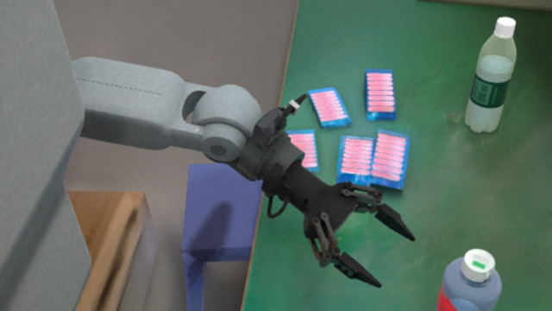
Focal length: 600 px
Operator: Need the farther of the clear bottle at (x=498, y=57) and the spot at (x=197, y=197) from the camera.
Robot: the spot at (x=197, y=197)
Operator: Need the farther of the spot at (x=201, y=98) and the spot at (x=26, y=174) from the camera.
Robot: the spot at (x=201, y=98)
Operator: Need the farther of the spot at (x=133, y=86) and the spot at (x=102, y=231) from the camera.
Robot: the spot at (x=102, y=231)
Operator: What is the direct line distance between the clear bottle at (x=498, y=57) and the spot at (x=184, y=252) (mm)?
Robot: ~766 millimeters
Operator: Is the spot at (x=199, y=306) in excess of 620 millimeters from the lens? Yes or no?
Robot: yes
Operator: Looking at this photo, what's the depth of the spot at (x=184, y=252) (mm)?
Robot: ~1346 millimeters
Operator: Estimate the distance that separates the spot at (x=26, y=174) and the spot at (x=201, y=98). I need it in mm.
Robot: ~388 millimeters
Operator: Report the point-to-point distance between the spot at (x=133, y=86) and the spot at (x=197, y=197). I need it in mm.
Robot: ~699 millimeters
